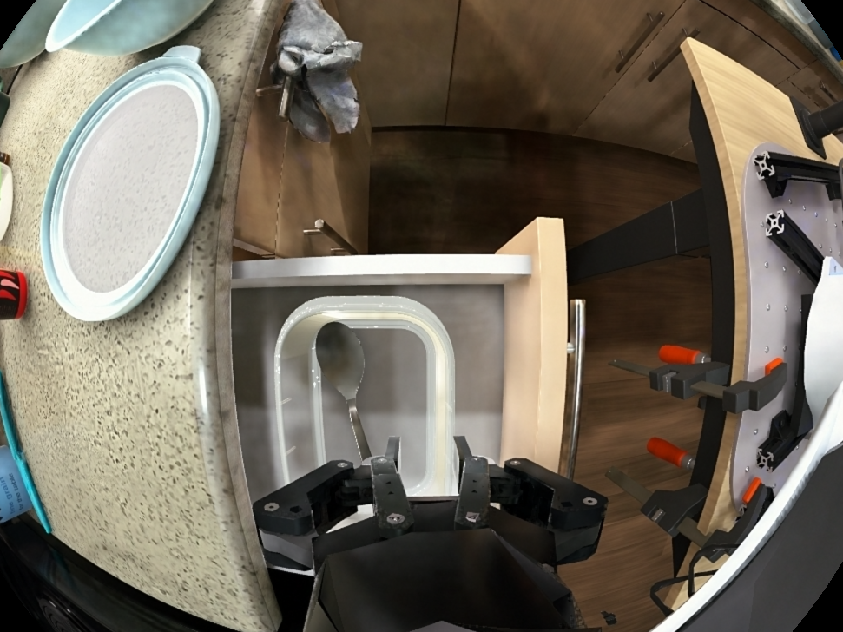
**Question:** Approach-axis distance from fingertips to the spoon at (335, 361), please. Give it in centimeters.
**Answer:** 8 cm

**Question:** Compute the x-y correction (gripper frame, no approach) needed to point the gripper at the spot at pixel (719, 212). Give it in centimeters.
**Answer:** right 32 cm and up 19 cm

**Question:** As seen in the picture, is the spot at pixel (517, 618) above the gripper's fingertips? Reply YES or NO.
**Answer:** NO

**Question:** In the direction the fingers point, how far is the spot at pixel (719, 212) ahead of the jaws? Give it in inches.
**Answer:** 2 in

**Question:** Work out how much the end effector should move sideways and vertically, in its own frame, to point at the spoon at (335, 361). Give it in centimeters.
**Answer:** left 8 cm and up 5 cm

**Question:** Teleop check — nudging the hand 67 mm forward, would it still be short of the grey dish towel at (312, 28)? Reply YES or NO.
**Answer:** NO

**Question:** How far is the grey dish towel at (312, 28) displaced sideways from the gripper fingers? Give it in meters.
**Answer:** left 0.11 m

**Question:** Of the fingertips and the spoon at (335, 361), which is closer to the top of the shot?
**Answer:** the spoon at (335, 361)

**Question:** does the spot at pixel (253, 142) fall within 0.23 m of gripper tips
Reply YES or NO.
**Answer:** NO

